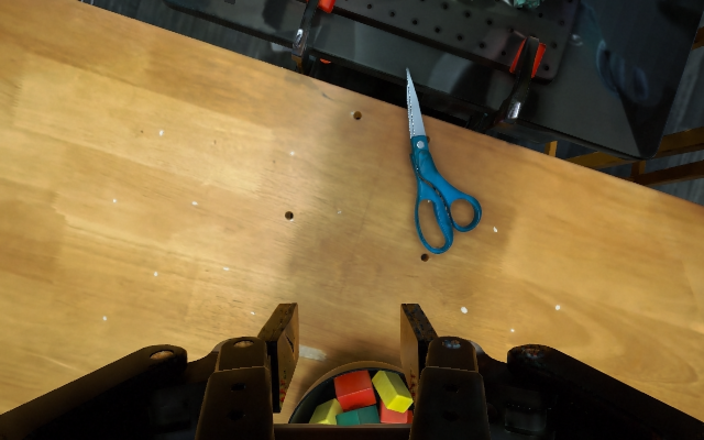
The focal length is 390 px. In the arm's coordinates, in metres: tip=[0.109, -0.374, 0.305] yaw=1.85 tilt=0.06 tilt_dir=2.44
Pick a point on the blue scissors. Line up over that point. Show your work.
Blue scissors: at (428, 167)
Where the gripper would land: (337, 241)
Gap right in the image ~ 0.099 m
Gap up in the image ~ 0.082 m
Image right, in the arm's axes = (cos(yaw), sin(yaw)) = (cos(1.85), sin(1.85)) = (-0.276, 0.961)
Image up, in the arm's axes = (-sin(yaw), cos(yaw)) = (-0.961, -0.276)
Move = gap right * image right + gap up * image up = 0.099 * (-0.276, 0.961) + 0.082 * (-0.961, -0.276) = (-0.106, 0.073) m
Target = tip + move = (0.109, -0.374) + (-0.106, 0.073) = (0.003, -0.301) m
Distance to move = sqrt((-0.106)**2 + 0.073**2) = 0.129 m
Already lined up (within 0.02 m)? 0.129 >= 0.02, so no
